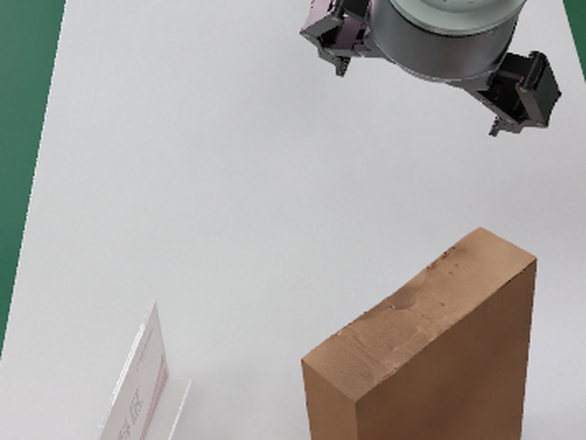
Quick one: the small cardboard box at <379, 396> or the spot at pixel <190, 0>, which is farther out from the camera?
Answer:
Measured from the camera, the farther of the spot at pixel <190, 0> and the small cardboard box at <379, 396> is the spot at pixel <190, 0>.
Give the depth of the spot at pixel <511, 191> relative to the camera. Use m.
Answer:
Looking through the camera, the spot at pixel <511, 191> is about 1.24 m away.
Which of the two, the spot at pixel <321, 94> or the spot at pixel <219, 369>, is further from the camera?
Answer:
Of the spot at pixel <321, 94> and the spot at pixel <219, 369>, the more remote from the camera is the spot at pixel <321, 94>.
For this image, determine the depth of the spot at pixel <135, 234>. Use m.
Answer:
The distance from the camera to the spot at pixel <135, 234> is 1.23 m.
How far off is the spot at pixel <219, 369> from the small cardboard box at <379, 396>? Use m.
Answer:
The real-world distance between the small cardboard box at <379, 396> and the spot at pixel <219, 369> is approximately 0.34 m.
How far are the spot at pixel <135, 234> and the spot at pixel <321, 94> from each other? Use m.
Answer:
The 3D distance between the spot at pixel <135, 234> and the spot at pixel <321, 94> comes to 0.28 m.
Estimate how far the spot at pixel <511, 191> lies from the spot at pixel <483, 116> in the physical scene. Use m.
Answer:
The spot at pixel <483, 116> and the spot at pixel <511, 191> sit about 0.12 m from each other.
